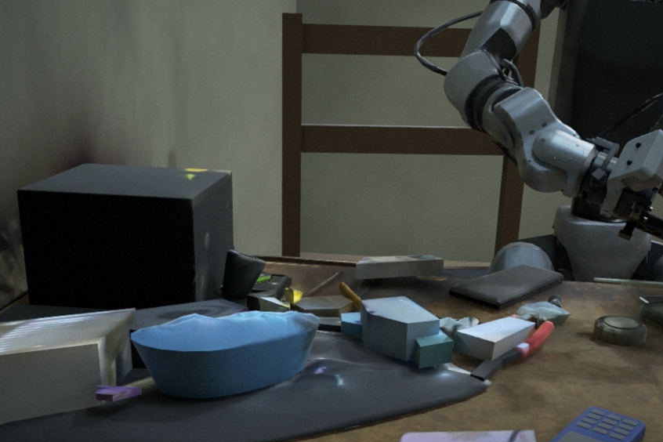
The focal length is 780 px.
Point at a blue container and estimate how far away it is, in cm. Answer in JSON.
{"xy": [203, 357], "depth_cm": 63.4}
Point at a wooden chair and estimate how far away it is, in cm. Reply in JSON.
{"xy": [342, 135], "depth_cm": 173.2}
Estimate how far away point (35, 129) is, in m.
1.14
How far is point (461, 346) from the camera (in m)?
0.77
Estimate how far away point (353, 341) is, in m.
0.79
